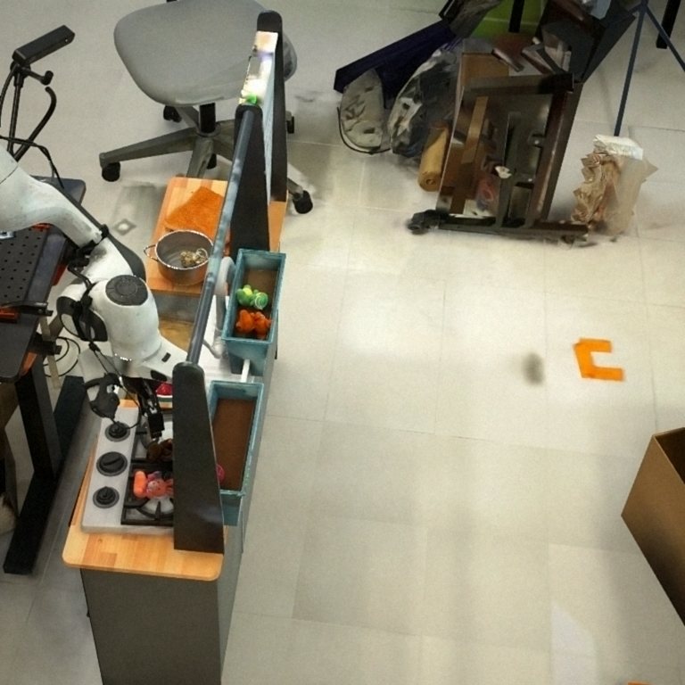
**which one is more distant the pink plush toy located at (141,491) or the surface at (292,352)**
The surface at (292,352) is further away.

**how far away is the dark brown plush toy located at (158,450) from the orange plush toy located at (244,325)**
Roughly 0.31m in a straight line.

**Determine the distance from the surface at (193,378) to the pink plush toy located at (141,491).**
~0.46m

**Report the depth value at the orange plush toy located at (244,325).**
I'd estimate 2.35m.

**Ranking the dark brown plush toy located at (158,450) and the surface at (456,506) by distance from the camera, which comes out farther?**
The surface at (456,506) is further.

